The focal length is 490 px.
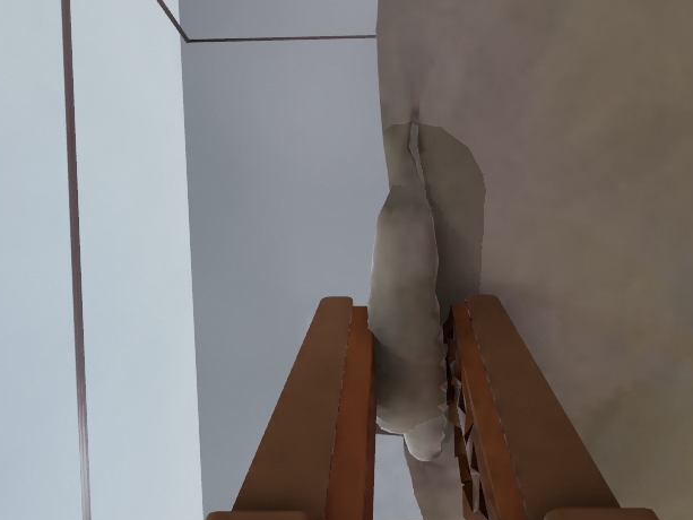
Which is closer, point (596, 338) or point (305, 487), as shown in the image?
point (305, 487)

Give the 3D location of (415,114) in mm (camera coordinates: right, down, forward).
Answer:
(9, -18, 61)

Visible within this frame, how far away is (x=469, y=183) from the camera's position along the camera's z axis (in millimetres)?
65

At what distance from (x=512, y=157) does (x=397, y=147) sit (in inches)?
0.66

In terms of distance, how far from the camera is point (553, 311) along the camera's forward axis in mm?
78

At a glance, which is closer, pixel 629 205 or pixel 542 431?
pixel 542 431

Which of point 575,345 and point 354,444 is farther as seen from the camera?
point 575,345

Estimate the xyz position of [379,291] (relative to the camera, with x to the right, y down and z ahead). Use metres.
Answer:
(0.004, 0.004, 0.058)

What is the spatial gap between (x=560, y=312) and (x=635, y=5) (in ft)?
0.151

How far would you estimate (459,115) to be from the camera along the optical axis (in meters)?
0.062

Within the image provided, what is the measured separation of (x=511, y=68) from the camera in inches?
2.41

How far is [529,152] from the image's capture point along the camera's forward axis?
2.57 inches

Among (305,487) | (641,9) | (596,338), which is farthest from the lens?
(596,338)

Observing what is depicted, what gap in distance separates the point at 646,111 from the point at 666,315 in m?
0.040

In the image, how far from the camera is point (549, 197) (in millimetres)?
69

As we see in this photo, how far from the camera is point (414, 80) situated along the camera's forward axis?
6.0 centimetres

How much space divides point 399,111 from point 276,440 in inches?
1.59

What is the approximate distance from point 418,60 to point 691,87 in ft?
0.144

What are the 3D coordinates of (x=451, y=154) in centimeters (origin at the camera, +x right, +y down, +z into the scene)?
(1.4, -1.4, 6.3)

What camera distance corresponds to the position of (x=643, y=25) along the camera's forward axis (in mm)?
63

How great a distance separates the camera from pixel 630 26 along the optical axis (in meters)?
0.063

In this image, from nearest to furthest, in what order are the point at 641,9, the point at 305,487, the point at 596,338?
the point at 305,487, the point at 641,9, the point at 596,338
